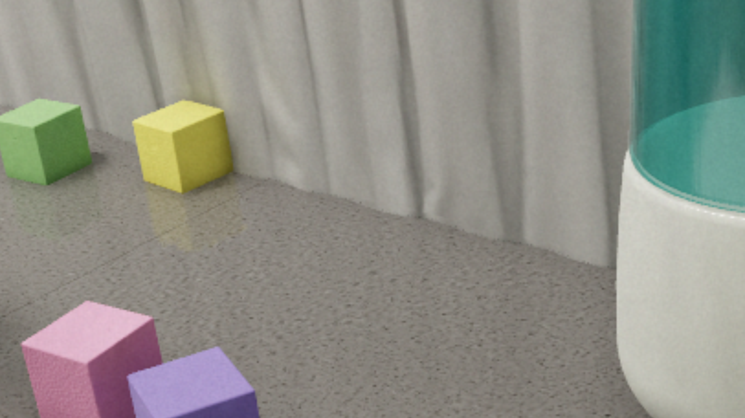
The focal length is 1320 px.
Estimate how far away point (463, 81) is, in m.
0.849
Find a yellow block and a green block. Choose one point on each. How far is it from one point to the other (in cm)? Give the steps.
Yellow block: pixel (191, 162), depth: about 103.9 cm
Green block: pixel (35, 151), depth: about 109.0 cm
Gap across the image: about 13.1 cm
Depth gap = 109.0 - 103.9 = 5.1 cm
Straight-line distance = sqrt(gap across the image^2 + depth gap^2) = sqrt(13.1^2 + 5.1^2) = 14.1 cm
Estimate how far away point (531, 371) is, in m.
0.740
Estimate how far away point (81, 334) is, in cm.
73.8
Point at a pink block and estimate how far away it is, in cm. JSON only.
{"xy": [76, 349], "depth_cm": 72.4}
